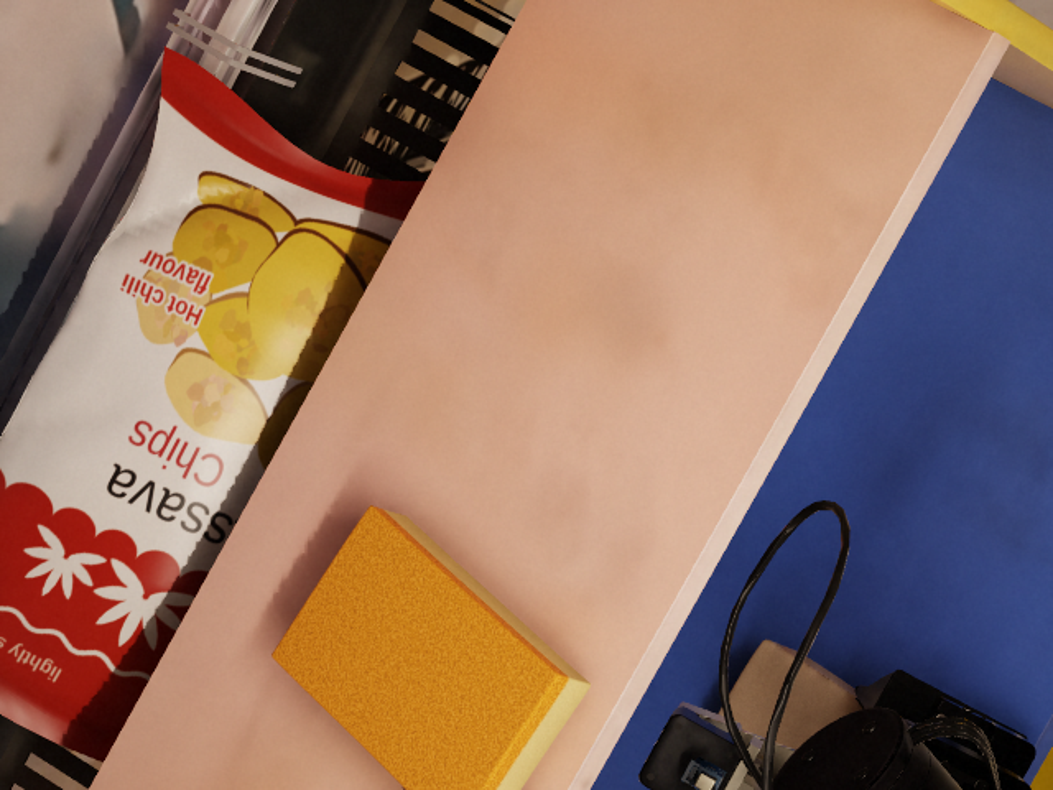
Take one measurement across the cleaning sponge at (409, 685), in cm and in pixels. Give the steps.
Actual size ≈ 7.2 cm
Endpoints: (358, 743), (492, 595)
Size in pixels = sqrt((492 - 358)^2 + (743 - 595)^2) = 200 px
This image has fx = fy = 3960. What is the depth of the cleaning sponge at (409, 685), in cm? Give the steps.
Distance from the camera = focal length * actual size / size in pixels = 3960 * 7.2 / 200 = 142.6 cm
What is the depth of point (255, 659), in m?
1.49
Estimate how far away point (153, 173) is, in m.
1.54
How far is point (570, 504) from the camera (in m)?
1.42
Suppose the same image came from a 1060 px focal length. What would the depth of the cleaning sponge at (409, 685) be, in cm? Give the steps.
Distance from the camera = focal length * actual size / size in pixels = 1060 * 7.2 / 200 = 38.2 cm
